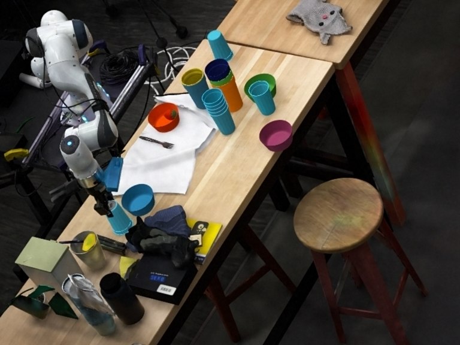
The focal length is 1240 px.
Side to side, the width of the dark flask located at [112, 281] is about nine centimetres.
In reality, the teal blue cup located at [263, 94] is six centimetres wide.
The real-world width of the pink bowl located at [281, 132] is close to twelve centimetres.
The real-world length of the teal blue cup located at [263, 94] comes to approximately thirteen centimetres.
